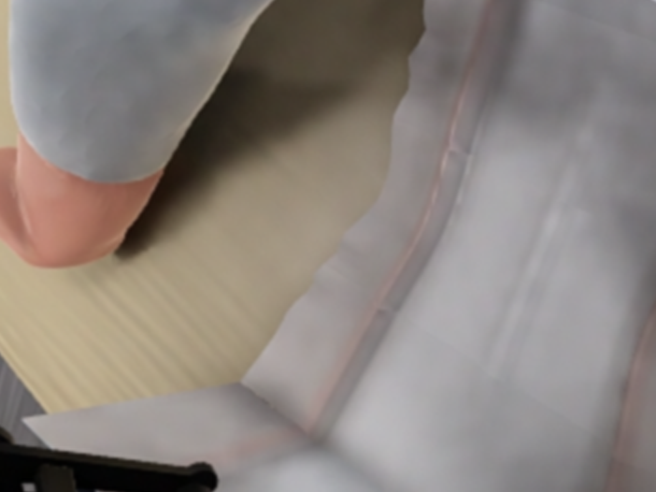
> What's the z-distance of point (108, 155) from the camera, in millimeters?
Estimated at 241 mm.
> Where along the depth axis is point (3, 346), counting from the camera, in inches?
It's about 14.2 in away.
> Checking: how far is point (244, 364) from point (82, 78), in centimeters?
Around 9.9 cm, point to point.
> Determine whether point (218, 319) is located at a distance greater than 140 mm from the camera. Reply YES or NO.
YES
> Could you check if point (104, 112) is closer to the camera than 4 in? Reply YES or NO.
NO
